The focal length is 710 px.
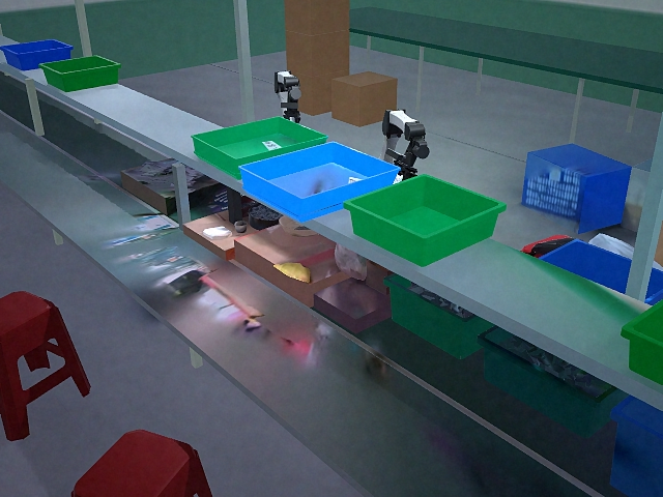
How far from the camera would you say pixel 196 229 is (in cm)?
302.7

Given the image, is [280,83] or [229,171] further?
[280,83]

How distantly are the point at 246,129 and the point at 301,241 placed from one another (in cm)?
60.5

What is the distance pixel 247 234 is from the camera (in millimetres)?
2976

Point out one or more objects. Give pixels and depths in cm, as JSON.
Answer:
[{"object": "yellow rag", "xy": [305, 272], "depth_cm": 256.6}, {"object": "blue crate", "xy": [577, 187], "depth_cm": 462.6}, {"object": "carton", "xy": [257, 250], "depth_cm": 275.7}]

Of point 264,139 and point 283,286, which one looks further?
point 264,139

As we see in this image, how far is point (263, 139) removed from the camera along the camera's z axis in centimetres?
309.4

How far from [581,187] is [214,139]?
264.8cm

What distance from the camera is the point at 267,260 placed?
105.61 inches

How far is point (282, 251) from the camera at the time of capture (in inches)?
108.15

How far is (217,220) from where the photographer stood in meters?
3.11

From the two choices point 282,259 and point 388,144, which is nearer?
point 282,259

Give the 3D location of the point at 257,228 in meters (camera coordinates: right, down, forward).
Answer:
(-0.314, -0.086, 3.007)

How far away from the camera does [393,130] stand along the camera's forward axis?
3.25 metres

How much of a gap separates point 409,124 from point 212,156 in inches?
33.40

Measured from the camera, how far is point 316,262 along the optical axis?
2661 mm

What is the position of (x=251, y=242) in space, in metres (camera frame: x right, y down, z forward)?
(-0.318, -0.023, 2.814)

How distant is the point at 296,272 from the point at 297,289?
2.41 inches
